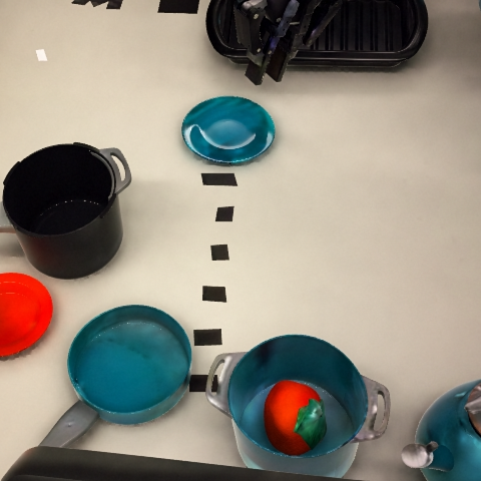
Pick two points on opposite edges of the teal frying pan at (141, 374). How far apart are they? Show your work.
True span ≈ 10.7 cm
Opposite edges: (67, 367), (177, 402)
Span in pixels = sqrt((177 - 67)^2 + (402 - 367)^2) = 115 px
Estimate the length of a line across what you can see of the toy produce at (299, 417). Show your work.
True span ≈ 5.2 cm
Opposite edges: (263, 417), (325, 417)
Span in pixels = 325 - 263 = 62 px
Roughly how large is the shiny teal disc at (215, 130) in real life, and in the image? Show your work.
True span ≈ 10.3 cm
Opposite edges: (181, 130), (274, 130)
Span in pixels = 274 - 181 = 93 px
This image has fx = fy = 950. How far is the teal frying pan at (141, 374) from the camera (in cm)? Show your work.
Depth = focal length * true span / span in pixels = 950 * 10.7 / 115 = 88.4 cm
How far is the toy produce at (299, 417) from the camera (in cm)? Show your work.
Depth = focal length * true span / span in pixels = 950 * 5.2 / 62 = 79.7 cm
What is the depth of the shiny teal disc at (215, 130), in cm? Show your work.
Depth = focal length * true span / span in pixels = 950 * 10.3 / 93 = 105.2 cm
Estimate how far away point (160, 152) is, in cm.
106.0
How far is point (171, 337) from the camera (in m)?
0.911
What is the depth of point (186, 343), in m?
0.882
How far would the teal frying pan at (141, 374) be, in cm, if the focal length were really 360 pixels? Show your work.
Depth = focal length * true span / span in pixels = 360 * 10.7 / 115 = 33.5 cm
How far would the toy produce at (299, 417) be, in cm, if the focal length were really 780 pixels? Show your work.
Depth = focal length * true span / span in pixels = 780 * 5.2 / 62 = 65.4 cm
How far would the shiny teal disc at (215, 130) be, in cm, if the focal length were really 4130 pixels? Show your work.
Depth = focal length * true span / span in pixels = 4130 * 10.3 / 93 = 457.4 cm
